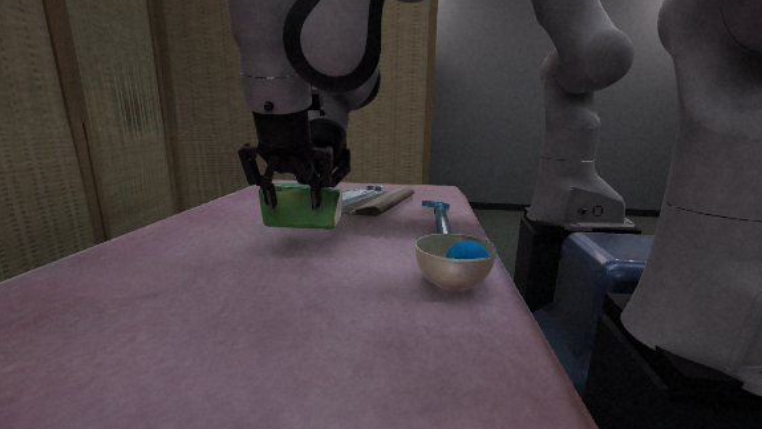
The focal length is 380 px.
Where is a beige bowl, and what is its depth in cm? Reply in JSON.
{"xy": [448, 272], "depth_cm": 49.8}
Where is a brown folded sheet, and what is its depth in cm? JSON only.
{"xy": [382, 203], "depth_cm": 95.0}
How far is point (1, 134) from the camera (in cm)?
77.1
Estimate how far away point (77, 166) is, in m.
0.942
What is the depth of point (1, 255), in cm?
77.4
